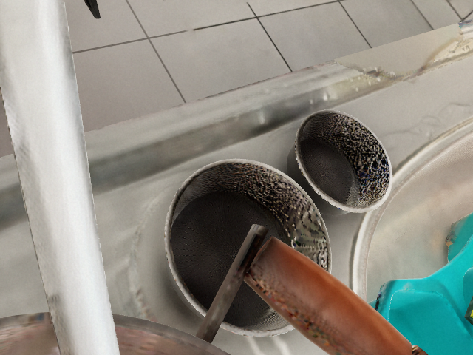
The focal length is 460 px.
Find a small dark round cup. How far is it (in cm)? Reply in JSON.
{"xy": [347, 146], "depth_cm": 29.1}
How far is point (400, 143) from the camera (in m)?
0.322
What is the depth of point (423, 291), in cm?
34.7
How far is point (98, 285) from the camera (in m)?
0.126
